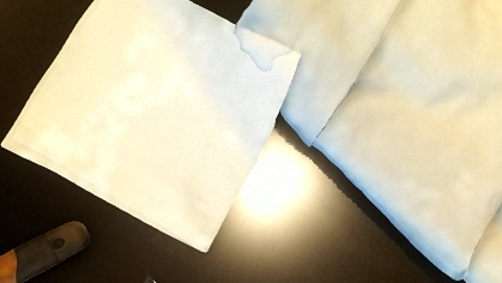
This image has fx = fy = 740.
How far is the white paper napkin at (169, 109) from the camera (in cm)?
54.9
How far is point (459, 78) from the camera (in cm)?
57.0
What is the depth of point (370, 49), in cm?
55.0
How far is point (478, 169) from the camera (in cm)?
54.5
